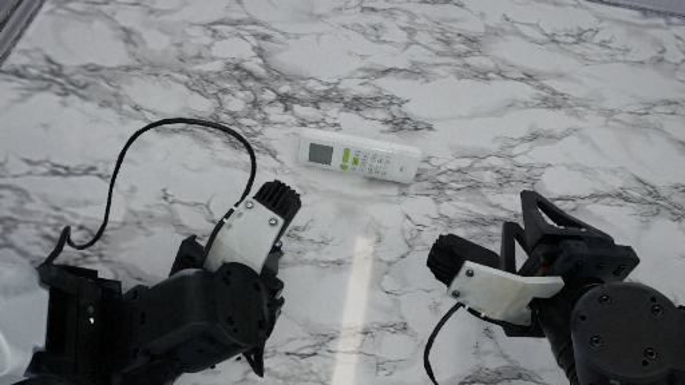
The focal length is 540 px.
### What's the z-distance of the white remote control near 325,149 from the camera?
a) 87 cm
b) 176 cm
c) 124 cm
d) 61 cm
d

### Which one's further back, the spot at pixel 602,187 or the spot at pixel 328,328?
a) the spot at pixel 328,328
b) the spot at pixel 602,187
b

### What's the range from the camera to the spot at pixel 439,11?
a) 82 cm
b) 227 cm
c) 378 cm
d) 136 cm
a

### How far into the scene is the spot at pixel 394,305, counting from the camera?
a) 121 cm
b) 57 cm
b

